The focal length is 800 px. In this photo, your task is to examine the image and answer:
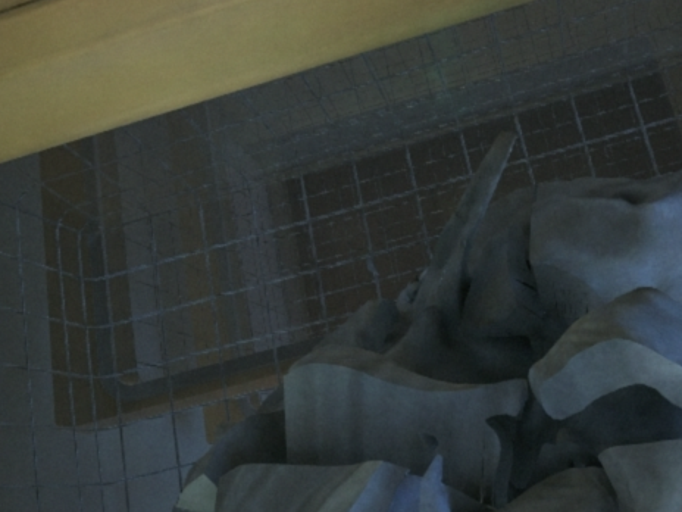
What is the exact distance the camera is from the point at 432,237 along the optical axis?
1.559 ft

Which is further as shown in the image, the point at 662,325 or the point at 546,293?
the point at 546,293

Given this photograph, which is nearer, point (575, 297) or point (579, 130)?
point (575, 297)

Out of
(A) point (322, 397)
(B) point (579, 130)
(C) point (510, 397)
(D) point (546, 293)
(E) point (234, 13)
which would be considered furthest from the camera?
(B) point (579, 130)

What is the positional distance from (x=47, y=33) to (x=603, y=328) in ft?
0.471

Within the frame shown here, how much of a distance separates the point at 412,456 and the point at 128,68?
12.4 cm

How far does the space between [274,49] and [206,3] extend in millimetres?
22

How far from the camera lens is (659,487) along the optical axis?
0.161m

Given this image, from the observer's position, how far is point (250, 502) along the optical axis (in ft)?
0.706

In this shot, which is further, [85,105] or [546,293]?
[546,293]

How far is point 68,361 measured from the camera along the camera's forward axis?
49.5 centimetres

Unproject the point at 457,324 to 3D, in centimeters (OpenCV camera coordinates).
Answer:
(4.2, 2.4, 28.4)

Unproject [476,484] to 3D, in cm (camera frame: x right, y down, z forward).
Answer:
(3.7, 6.2, 21.4)

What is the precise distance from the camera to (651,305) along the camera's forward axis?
0.666ft

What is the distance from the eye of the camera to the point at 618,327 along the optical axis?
0.179m

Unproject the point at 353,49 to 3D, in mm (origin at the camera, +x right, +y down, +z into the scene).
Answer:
(3, -51, 202)

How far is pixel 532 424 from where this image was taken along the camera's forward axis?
20.8cm

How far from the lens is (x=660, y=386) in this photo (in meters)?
0.176

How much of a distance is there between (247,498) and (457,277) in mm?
105

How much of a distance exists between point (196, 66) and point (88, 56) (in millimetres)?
24

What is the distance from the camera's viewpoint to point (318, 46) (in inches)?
7.81

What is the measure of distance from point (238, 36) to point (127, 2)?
0.082 feet

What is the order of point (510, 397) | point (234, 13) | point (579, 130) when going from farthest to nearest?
point (579, 130), point (510, 397), point (234, 13)
